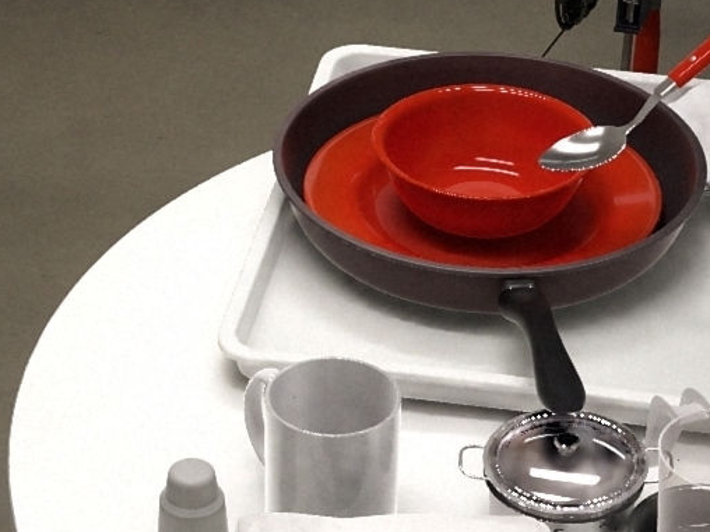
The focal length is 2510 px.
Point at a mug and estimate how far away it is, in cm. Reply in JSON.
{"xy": [343, 469], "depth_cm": 147.8}
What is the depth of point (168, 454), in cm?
160.7
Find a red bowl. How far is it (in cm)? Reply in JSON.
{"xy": [433, 145], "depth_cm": 185.8}
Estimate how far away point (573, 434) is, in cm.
152.0
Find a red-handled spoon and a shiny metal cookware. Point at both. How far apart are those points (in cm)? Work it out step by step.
Red-handled spoon: at (587, 144), depth ≈ 170.8 cm
Shiny metal cookware: at (533, 457), depth ≈ 151.9 cm
Offset across the image ≈ 21.4 cm
Depth offset = 170.8 − 151.9 = 18.9 cm
Total distance = √(offset across the image² + depth offset²) = √(21.4² + 18.9²) = 28.6 cm
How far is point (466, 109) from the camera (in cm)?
186.0
